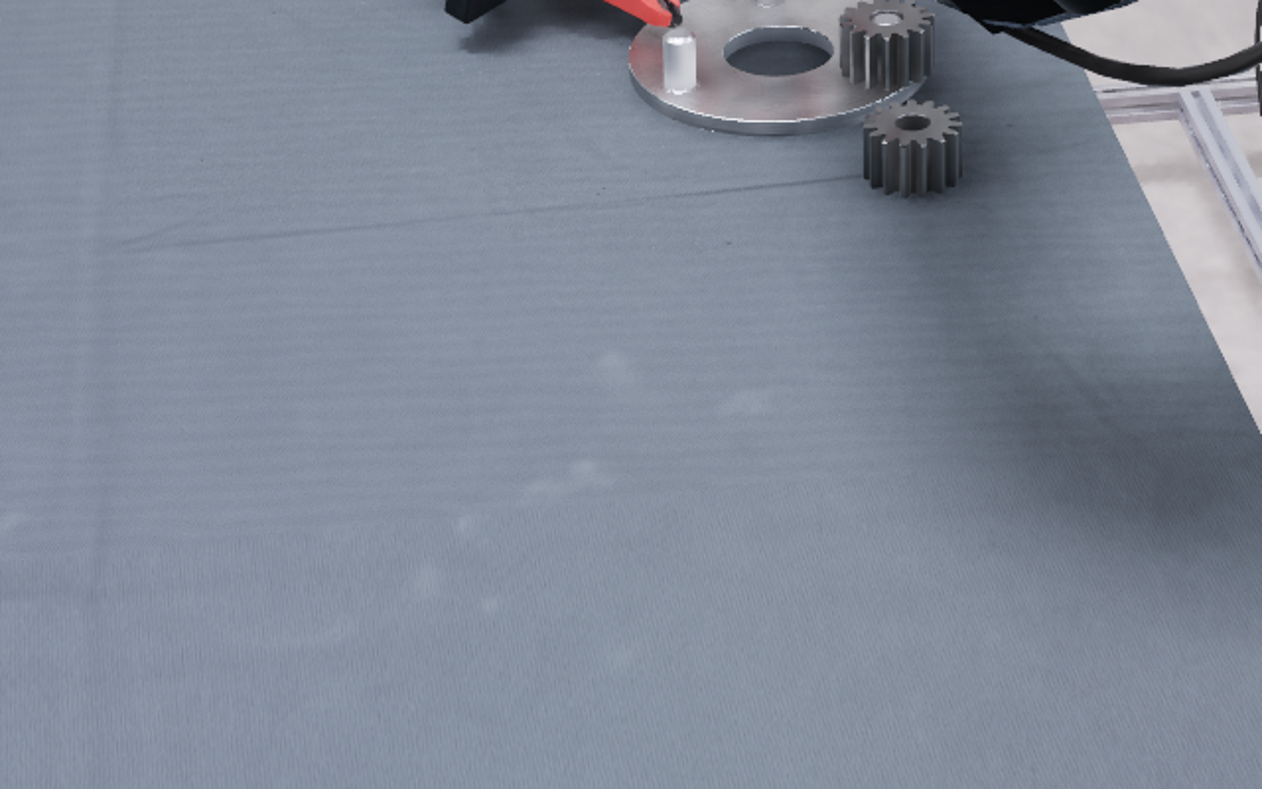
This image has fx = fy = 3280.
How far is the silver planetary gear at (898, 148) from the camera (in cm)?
140.6
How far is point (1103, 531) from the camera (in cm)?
118.5
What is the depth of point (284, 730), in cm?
111.2
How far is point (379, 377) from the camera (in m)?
1.297
